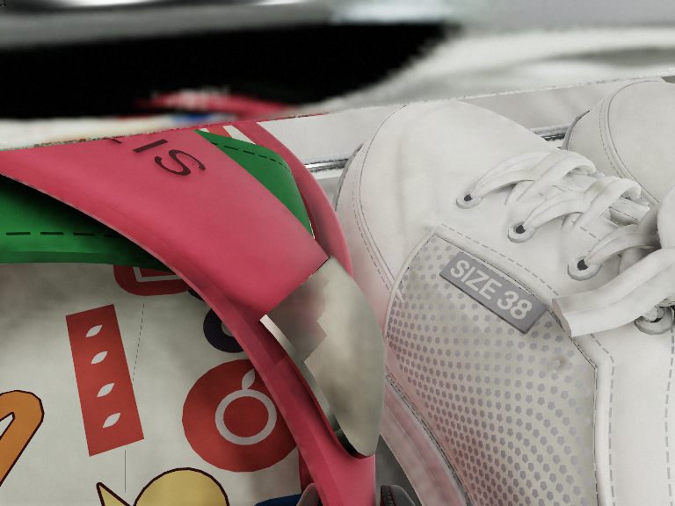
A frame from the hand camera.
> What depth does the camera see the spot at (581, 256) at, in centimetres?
13.9 centimeters.
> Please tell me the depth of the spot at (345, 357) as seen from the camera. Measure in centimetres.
10.2 centimeters.
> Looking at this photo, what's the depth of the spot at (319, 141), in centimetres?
32.0 centimeters.
